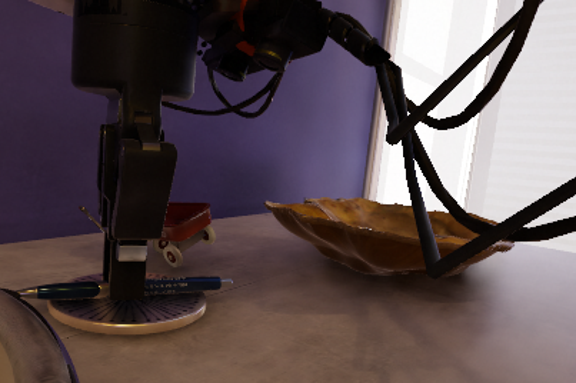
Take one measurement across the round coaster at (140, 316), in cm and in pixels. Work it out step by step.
True span ≈ 8.9 cm
Edge pixels: (57, 319), (204, 310)
Span in pixels = sqrt((204 - 57)^2 + (319 - 310)^2) = 147 px
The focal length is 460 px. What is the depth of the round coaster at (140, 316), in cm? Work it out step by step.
Depth = focal length * true span / span in pixels = 460 * 8.9 / 147 = 27.9 cm
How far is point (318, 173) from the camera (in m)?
0.967
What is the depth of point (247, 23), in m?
0.282
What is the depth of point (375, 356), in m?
0.264
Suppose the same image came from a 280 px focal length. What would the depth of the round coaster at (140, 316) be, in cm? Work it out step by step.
Depth = focal length * true span / span in pixels = 280 * 8.9 / 147 = 17.0 cm
